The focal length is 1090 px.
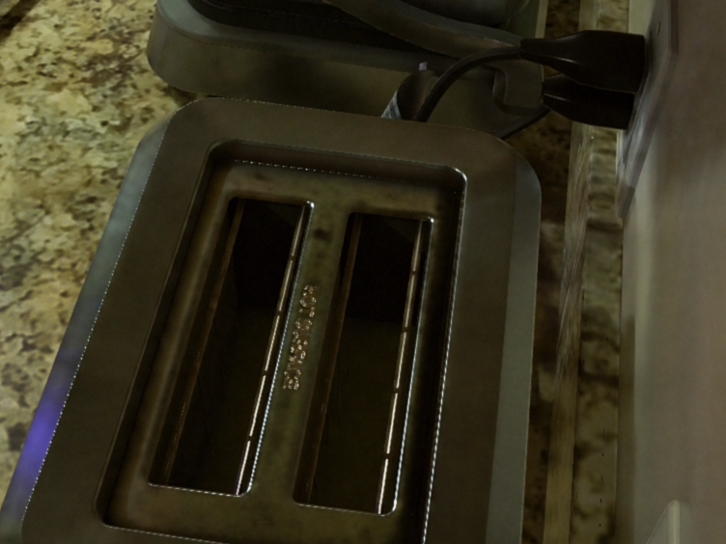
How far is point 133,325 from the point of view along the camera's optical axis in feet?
1.434

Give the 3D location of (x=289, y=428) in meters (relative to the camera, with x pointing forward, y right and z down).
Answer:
(0.422, -0.028, 0.060)

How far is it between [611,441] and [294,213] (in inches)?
7.32

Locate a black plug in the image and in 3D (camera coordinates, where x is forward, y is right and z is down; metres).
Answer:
[611,61], at (0.538, 0.124, -0.105)

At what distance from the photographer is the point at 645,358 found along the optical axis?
479mm

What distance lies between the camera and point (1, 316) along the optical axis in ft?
2.220

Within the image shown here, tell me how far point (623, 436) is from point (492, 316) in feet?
0.369

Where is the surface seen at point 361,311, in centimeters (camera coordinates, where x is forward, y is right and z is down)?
(56.7, -0.1, 2.0)

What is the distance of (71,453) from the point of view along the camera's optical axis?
0.402 meters

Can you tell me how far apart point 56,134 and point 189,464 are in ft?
1.145

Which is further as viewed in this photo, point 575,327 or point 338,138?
point 575,327

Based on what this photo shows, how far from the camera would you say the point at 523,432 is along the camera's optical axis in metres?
0.421

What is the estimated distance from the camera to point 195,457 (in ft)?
1.698

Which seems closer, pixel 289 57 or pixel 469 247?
pixel 469 247

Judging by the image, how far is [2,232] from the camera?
0.716m

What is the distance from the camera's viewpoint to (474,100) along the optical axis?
732 millimetres

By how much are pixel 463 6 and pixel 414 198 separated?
233 mm
